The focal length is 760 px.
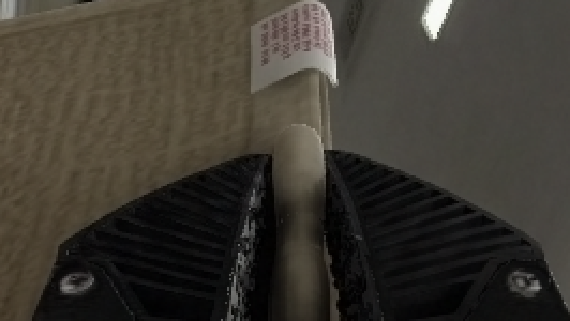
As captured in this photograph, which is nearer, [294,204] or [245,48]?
[294,204]

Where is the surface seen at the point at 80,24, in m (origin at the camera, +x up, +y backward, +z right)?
(0.042, -0.235, -0.063)

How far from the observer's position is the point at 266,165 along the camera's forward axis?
147mm

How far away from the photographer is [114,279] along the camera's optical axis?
10.6cm

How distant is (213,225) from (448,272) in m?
0.04

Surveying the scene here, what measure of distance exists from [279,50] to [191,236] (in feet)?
0.29

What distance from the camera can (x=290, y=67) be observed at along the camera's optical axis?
7.45 inches

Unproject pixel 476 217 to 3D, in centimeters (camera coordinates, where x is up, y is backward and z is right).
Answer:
(-0.9, -12.2, 3.1)

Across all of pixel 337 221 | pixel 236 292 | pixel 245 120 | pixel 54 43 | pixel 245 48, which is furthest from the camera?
pixel 54 43

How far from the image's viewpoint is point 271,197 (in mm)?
154

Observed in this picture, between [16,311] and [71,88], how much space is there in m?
0.07

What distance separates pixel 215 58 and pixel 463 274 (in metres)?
0.11

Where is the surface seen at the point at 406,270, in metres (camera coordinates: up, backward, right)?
(-0.016, -0.110, 0.018)

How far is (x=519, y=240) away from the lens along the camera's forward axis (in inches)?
4.58

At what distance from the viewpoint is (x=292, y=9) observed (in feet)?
0.67

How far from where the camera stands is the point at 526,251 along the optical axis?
11.3 cm

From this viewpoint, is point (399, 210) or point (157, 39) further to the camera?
point (157, 39)

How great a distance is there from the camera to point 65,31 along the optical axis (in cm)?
23.4

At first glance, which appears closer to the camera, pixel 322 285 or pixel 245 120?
pixel 322 285

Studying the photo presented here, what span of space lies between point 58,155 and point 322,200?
89 millimetres

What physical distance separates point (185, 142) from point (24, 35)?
0.08m

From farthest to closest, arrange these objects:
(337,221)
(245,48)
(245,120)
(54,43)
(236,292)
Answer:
(54,43), (245,48), (245,120), (337,221), (236,292)

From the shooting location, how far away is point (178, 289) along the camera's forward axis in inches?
4.10
